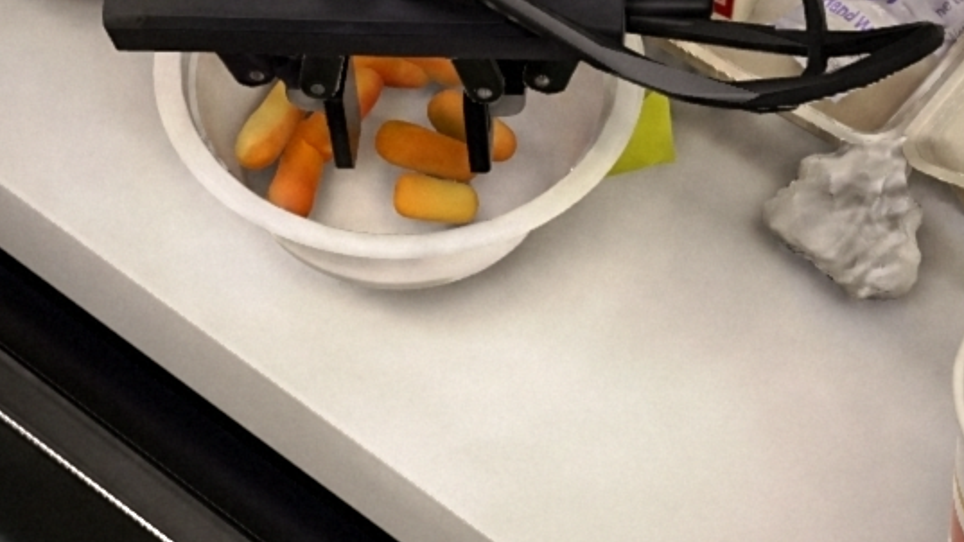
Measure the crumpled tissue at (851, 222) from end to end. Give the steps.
Real span ≈ 4.9 cm
Edge pixels: (771, 232), (922, 214)
Apparent span = sqrt((922 - 771)^2 + (232 - 214)^2) = 152 px
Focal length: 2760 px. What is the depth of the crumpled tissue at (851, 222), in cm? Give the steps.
Distance = focal length * real span / apparent span = 2760 * 4.9 / 152 = 89.0 cm
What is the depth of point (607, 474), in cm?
84.4
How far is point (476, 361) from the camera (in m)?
0.870
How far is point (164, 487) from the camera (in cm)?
90.0
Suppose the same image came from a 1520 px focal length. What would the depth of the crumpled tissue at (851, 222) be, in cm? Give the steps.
Distance = focal length * real span / apparent span = 1520 * 4.9 / 152 = 49.0 cm
